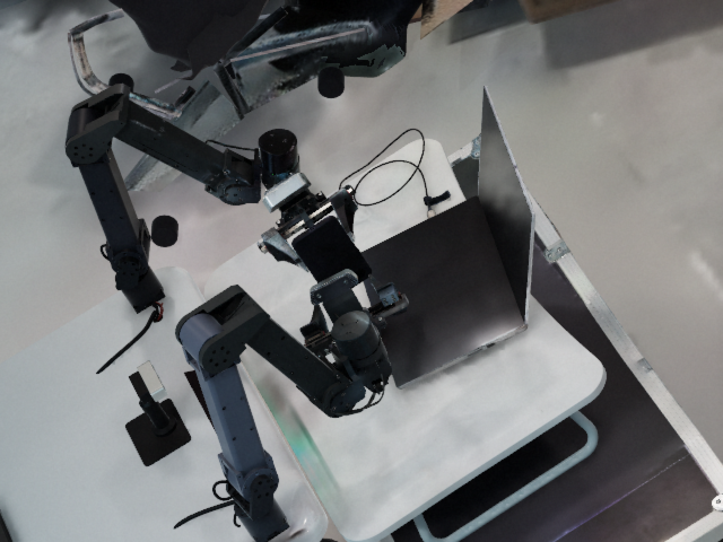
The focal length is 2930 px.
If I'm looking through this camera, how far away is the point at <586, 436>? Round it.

approx. 15 feet

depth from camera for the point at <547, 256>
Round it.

approx. 16 feet

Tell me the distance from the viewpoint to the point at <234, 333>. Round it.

approx. 13 feet

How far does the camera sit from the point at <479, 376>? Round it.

approx. 15 feet

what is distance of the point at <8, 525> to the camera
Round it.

approx. 15 feet

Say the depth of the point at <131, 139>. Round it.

approx. 15 feet

